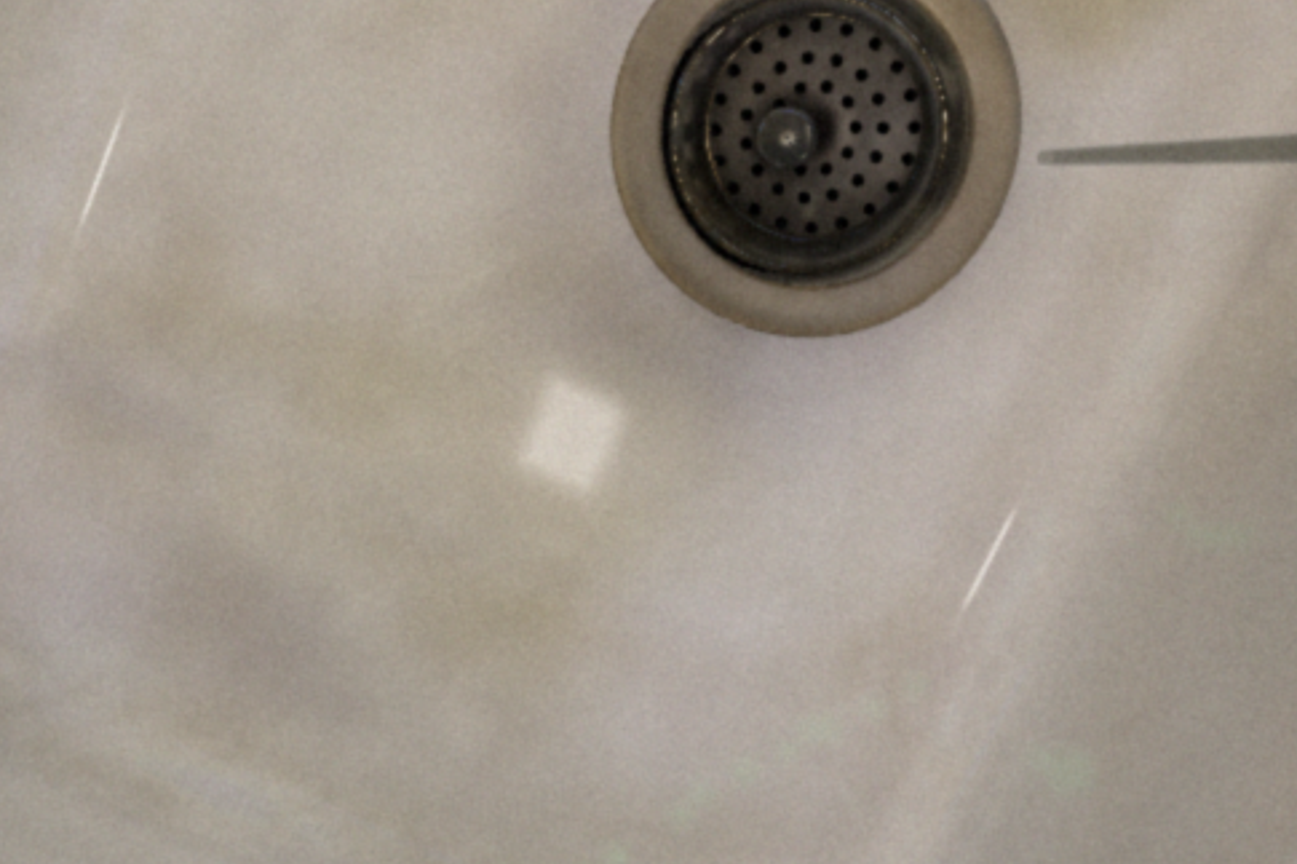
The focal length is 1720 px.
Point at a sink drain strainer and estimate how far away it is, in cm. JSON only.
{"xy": [806, 132], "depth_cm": 51.1}
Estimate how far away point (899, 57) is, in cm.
50.9
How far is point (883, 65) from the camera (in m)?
0.511
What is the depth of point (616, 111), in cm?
48.0
